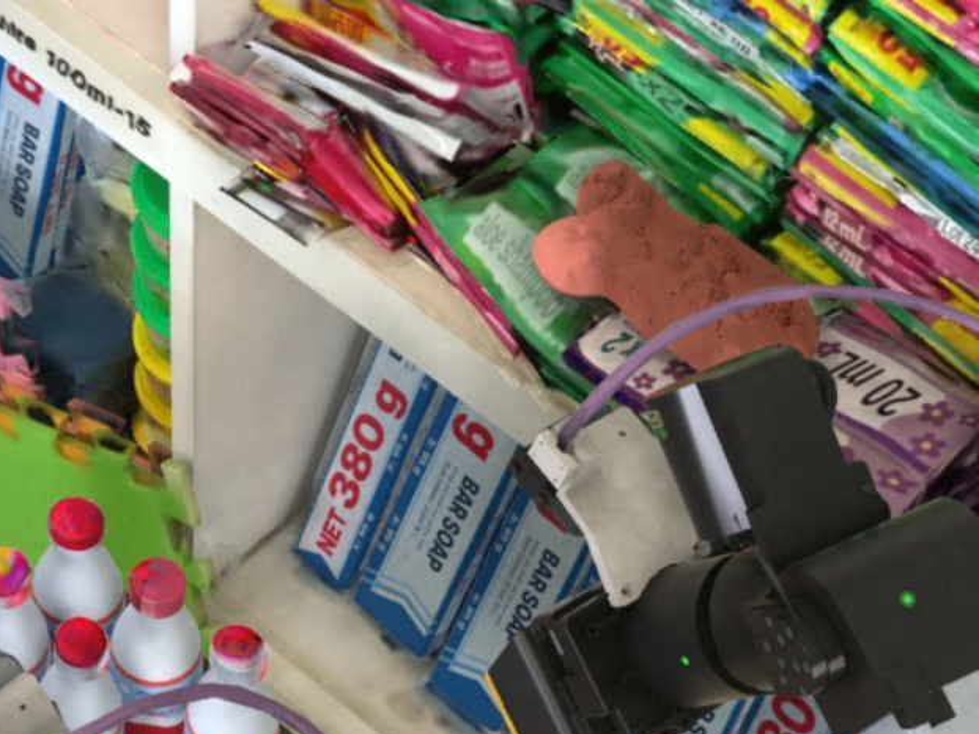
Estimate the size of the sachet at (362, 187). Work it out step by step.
Actual size ~ 6.9 cm
Opposite edges: (321, 139), (406, 237)
Size in pixels = sqrt((406 - 321)**2 + (237 - 139)**2) = 130 px
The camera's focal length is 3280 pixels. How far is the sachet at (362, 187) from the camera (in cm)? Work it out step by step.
Depth = focal length * actual size / size in pixels = 3280 * 6.9 / 130 = 174.1 cm
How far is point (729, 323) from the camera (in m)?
1.63
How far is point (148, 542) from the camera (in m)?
2.11
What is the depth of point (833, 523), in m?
1.20
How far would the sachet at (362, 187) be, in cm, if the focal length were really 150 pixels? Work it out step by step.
Depth = focal length * actual size / size in pixels = 150 * 6.9 / 130 = 8.0 cm
